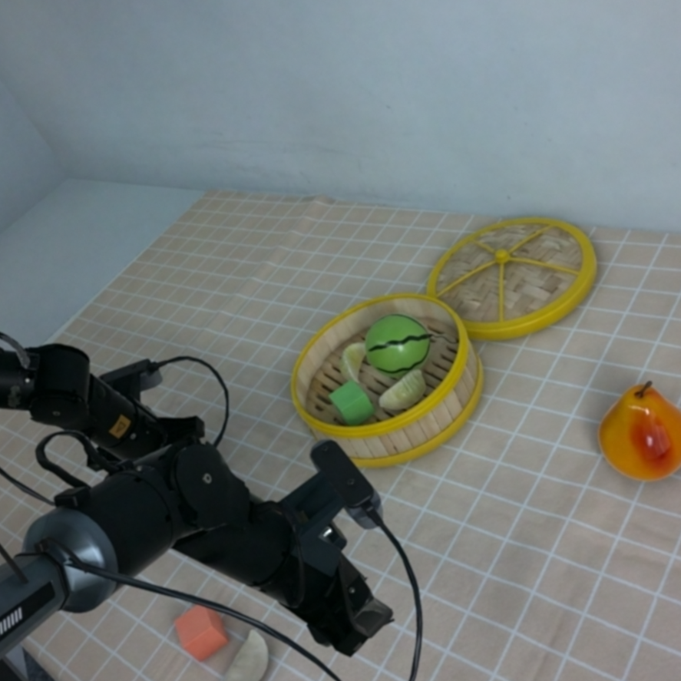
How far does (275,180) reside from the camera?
1387 millimetres

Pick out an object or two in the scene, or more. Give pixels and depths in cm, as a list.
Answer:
- green cube block (353, 404): 84.2 cm
- green dumpling (411, 381): 84.1 cm
- green striped watermelon ball (410, 345): 83.6 cm
- orange cube block (200, 639): 73.4 cm
- yellow rimmed steamer lid (493, 300): 91.9 cm
- white dumpling (246, 670): 70.6 cm

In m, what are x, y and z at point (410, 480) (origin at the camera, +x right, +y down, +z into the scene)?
(0.075, 0.150, 0.806)

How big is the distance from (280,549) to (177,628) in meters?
0.296

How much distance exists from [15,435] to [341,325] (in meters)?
0.576

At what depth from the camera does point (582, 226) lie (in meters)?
0.992

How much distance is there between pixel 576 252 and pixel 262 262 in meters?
0.530

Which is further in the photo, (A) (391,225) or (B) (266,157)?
(B) (266,157)

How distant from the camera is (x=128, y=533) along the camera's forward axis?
0.408 m

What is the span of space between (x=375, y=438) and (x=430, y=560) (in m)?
0.142

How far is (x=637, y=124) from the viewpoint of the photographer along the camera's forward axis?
845mm

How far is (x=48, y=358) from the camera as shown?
28.87 inches

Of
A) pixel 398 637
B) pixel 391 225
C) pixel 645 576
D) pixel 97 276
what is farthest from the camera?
pixel 97 276

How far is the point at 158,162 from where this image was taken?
5.285 ft

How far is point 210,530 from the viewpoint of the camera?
477 millimetres

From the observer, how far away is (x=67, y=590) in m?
0.379

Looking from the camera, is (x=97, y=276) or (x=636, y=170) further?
(x=97, y=276)

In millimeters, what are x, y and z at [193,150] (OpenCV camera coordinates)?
(-291, -376, 1486)
